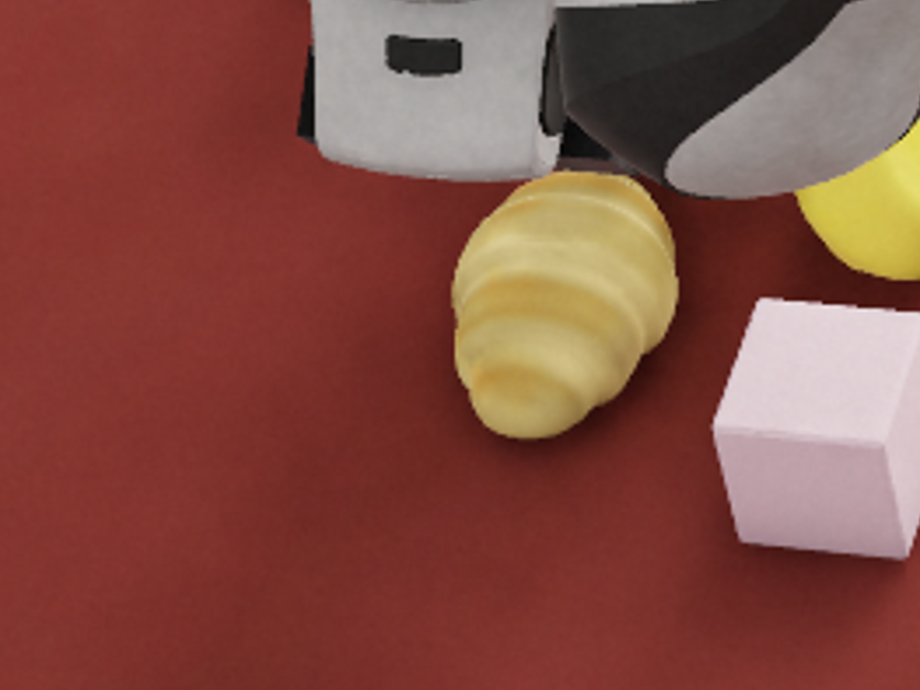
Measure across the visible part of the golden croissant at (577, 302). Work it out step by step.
Actual span ≈ 6.4 cm
Edges: (455, 309), (674, 298)
Span in pixels = sqrt((674 - 455)^2 + (309 - 298)^2) = 219 px
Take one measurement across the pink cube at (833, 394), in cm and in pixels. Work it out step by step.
Actual span ≈ 6.9 cm
Edges: (818, 549), (843, 305)
Span in pixels = sqrt((843 - 818)^2 + (549 - 305)^2) = 245 px
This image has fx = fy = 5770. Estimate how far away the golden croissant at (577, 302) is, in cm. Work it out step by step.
Depth = focal length * actual span / span in pixels = 5770 * 6.4 / 219 = 168.6 cm
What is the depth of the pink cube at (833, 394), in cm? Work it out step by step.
Depth = focal length * actual span / span in pixels = 5770 * 6.9 / 245 = 162.5 cm
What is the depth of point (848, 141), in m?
1.419
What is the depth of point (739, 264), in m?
1.708
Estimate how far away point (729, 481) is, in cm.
161.0
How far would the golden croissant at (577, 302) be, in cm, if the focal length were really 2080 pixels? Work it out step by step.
Depth = focal length * actual span / span in pixels = 2080 * 6.4 / 219 = 60.8 cm
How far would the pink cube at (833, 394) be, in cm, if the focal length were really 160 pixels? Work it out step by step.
Depth = focal length * actual span / span in pixels = 160 * 6.9 / 245 = 4.5 cm
